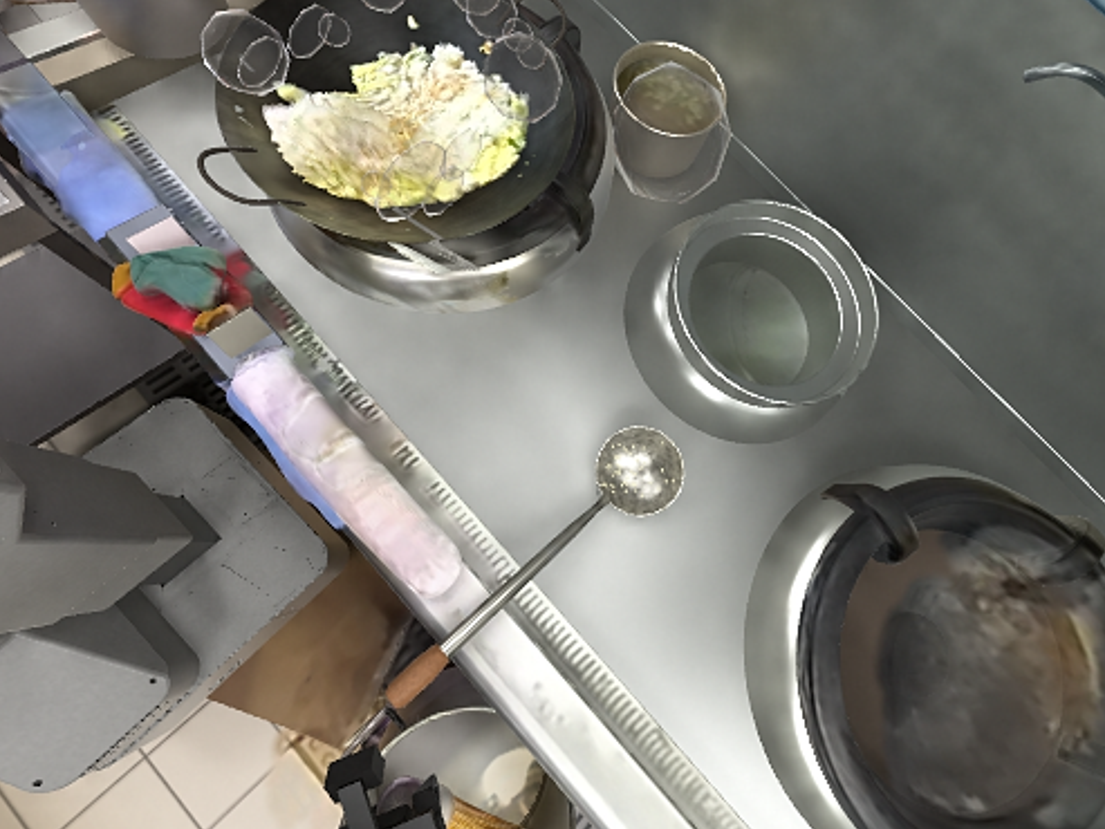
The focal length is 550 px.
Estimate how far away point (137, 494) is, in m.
0.890
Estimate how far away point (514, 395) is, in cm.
82.6
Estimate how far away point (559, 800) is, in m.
0.853
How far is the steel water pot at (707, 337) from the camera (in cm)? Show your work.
Physical size ≈ 38.7 cm
Edge pixels: (663, 404), (836, 231)
Size in pixels = √((836 − 663)² + (404 − 231)²) = 245 px
Distance from the camera = focal length × physical size ÷ size in pixels = 550 × 38.7 ÷ 245 = 86.9 cm
